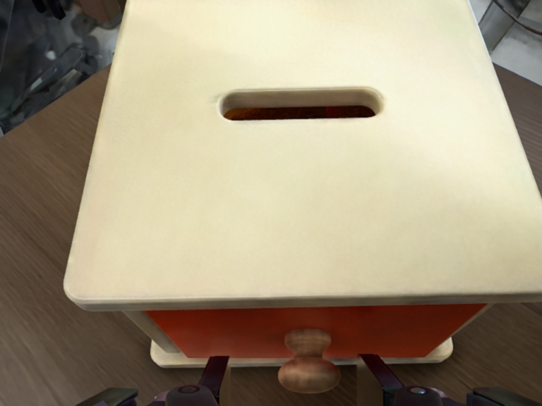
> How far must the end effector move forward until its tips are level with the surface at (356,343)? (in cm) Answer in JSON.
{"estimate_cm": 2.4}
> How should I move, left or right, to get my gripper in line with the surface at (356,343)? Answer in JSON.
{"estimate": "right"}
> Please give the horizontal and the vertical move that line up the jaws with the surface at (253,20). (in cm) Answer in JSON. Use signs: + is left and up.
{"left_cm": 1.6, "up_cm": 14.4}
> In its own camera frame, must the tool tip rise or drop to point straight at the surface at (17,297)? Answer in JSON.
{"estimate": "up"}
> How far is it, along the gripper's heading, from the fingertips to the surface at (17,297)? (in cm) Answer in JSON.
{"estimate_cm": 7.9}
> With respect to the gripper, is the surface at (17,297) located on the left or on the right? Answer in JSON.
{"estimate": "left"}
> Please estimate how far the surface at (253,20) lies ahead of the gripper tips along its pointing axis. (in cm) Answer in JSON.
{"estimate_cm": 1.4}
